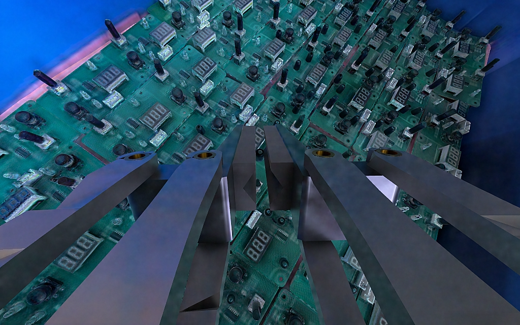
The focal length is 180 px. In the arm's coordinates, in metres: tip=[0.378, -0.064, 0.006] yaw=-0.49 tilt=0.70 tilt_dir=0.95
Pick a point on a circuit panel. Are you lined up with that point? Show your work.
Circuit panel: at (137, 118)
Spot straight below the gripper: (252, 164)
Gap right in the image ≈ -0.106 m
Gap up in the image ≈ 0.043 m
Image right, in the arm's axes = (cos(yaw), sin(yaw)) = (cos(-0.49), sin(-0.49)) = (0.882, -0.471)
Image up, in the arm's axes = (-sin(yaw), cos(yaw)) = (0.471, 0.882)
Move = gap right · image right + gap up · image up = -0.106 · (0.882, -0.471) + 0.043 · (0.471, 0.882) = (-0.073, 0.088) m
Goal = tip + move = (0.378, -0.064) + (-0.073, 0.088) = (0.305, 0.024) m
Length of the move = √((-0.073)² + 0.088²) = 0.114 m
Lined up (within 0.02 m)? 0.114 ≥ 0.02, so no
